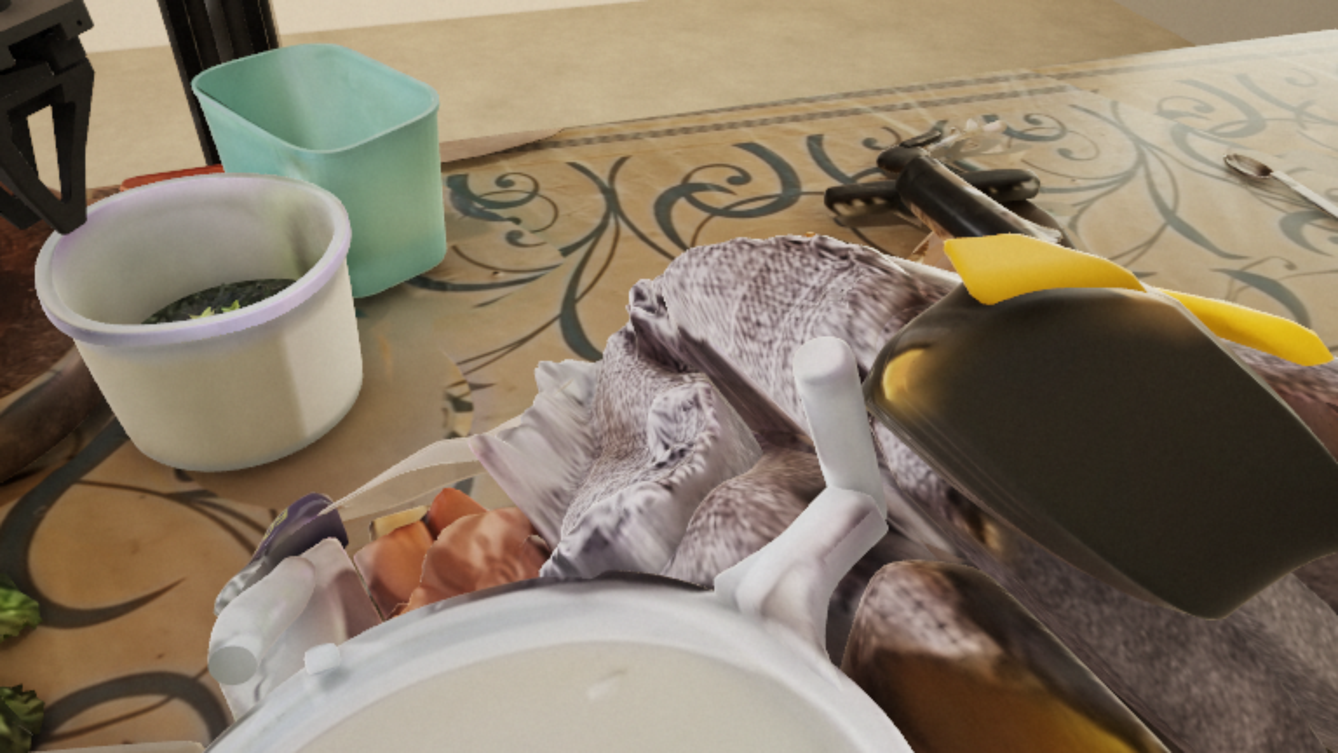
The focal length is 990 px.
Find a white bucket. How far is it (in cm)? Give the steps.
Pixel: (133, 260)
Endpoints: (186, 176), (211, 472)
Size in the image = sqrt((211 - 186)^2 + (472 - 176)^2) = 297 px
Actual size: about 17.0 cm
Distance = focal length * actual size / size in the image = 990 * 17.0 / 297 = 56.7 cm
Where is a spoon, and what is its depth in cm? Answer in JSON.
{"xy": [1241, 164], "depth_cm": 82.7}
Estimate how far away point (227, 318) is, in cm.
46.3
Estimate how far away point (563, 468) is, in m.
0.442
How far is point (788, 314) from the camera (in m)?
0.391
